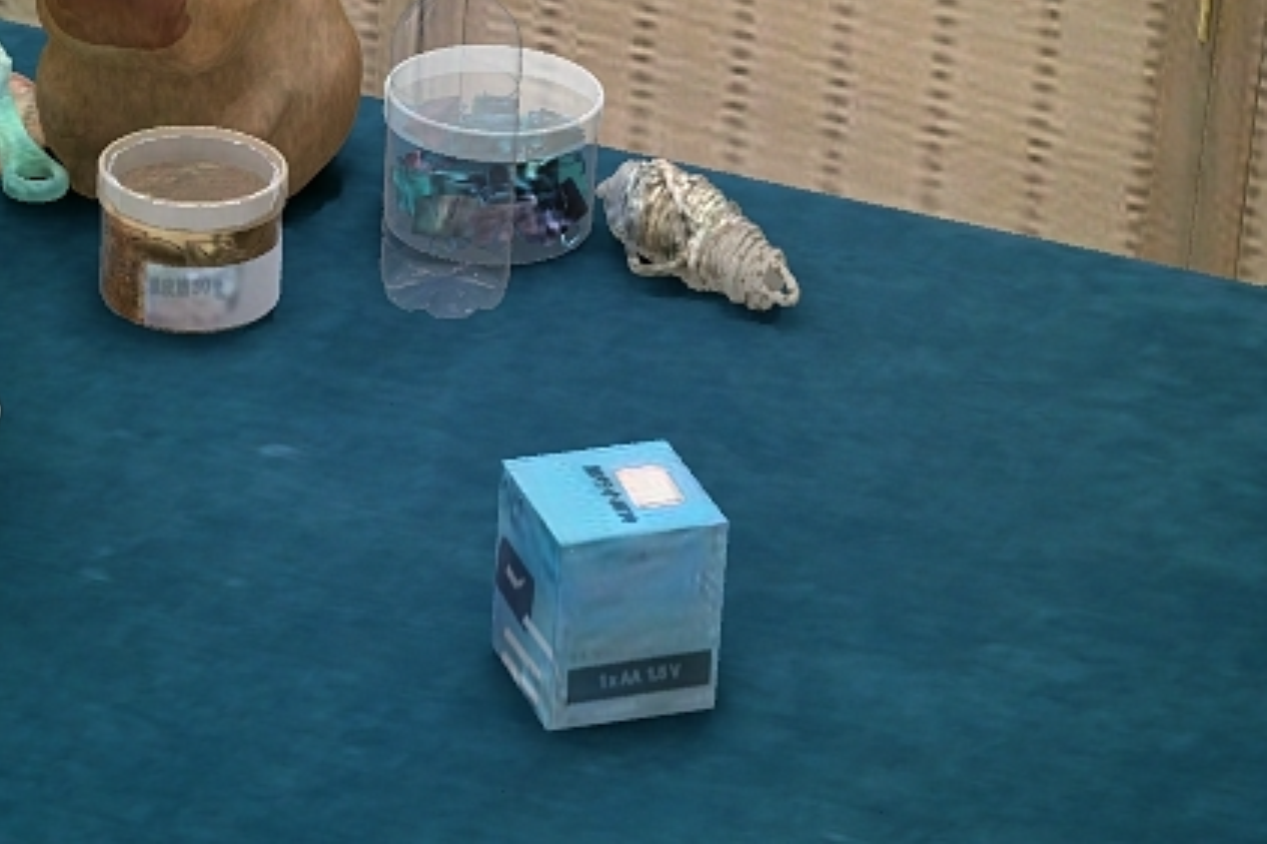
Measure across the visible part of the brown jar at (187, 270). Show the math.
Physical size ≈ 8.0 cm
Edge pixels: (99, 269), (279, 272)
Size in the image = √((279 - 99)² + (272 - 269)²) = 180 px
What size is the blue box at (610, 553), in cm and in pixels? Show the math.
Physical size ≈ 11.0 cm
Edge pixels: (610, 447), (610, 720)
Size in the image = 720 - 447 = 273 px
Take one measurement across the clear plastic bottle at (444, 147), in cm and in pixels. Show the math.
Physical size ≈ 5.7 cm
Edge pixels: (387, 144), (515, 151)
Size in the image = √((515 - 387)² + (151 - 144)²) = 128 px
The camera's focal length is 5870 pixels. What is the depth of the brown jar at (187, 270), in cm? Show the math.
Distance = focal length · physical size / size in the image = 5870 · 8.0 / 180 = 260.9 cm
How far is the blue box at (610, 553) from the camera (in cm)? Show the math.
Distance = focal length · physical size / size in the image = 5870 · 11.0 / 273 = 236.5 cm
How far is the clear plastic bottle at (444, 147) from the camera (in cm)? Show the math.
Distance = focal length · physical size / size in the image = 5870 · 5.7 / 128 = 261.4 cm
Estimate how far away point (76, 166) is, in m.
2.702
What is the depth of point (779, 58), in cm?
326.3
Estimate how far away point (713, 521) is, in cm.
228.3
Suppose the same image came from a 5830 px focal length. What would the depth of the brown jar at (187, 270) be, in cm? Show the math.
Distance = focal length · physical size / size in the image = 5830 · 8.0 / 180 = 259.1 cm
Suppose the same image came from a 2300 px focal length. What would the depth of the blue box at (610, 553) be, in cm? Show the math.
Distance = focal length · physical size / size in the image = 2300 · 11.0 / 273 = 92.7 cm
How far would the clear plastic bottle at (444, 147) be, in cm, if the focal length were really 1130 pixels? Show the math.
Distance = focal length · physical size / size in the image = 1130 · 5.7 / 128 = 50.3 cm
